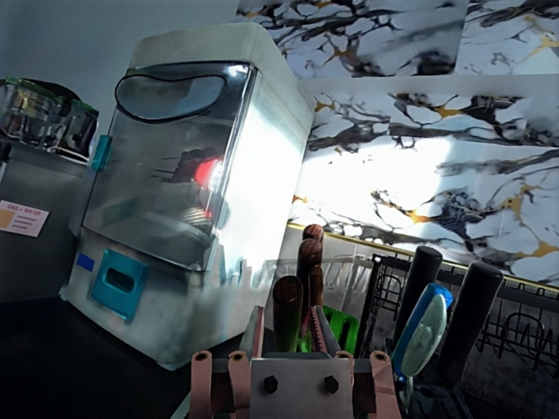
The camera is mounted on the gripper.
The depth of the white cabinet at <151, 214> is 51 cm.
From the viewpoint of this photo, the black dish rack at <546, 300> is 31 cm away.
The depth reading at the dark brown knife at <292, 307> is 18 cm.
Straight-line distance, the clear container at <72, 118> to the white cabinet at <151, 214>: 36 cm.
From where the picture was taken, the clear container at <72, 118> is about 63 cm away.
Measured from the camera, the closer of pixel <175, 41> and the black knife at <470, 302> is the black knife at <470, 302>.
